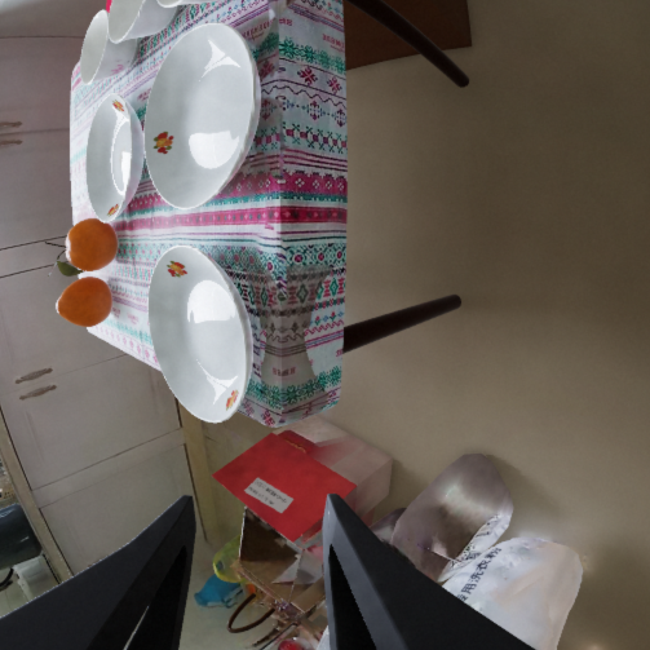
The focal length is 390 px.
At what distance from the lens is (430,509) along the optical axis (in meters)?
0.746

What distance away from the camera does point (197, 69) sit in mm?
315

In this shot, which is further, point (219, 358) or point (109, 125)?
point (109, 125)

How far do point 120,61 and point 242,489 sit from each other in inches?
34.31

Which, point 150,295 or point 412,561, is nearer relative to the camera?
point 150,295

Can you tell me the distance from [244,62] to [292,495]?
0.819 m

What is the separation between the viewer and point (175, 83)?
329 millimetres

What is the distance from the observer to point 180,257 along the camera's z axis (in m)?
0.364

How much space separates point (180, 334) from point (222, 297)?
96 millimetres

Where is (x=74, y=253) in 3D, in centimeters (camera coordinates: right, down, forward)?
(-33.8, -10.9, 45.6)

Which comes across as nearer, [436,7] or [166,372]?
[166,372]

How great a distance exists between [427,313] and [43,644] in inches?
25.69

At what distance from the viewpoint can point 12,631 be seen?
3.0 centimetres

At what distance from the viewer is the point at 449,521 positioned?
2.314 feet

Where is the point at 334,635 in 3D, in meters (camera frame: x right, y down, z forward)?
(0.005, 0.076, 0.076)

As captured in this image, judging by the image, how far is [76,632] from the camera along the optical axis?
0.035 meters

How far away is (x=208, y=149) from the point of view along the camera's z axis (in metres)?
0.332
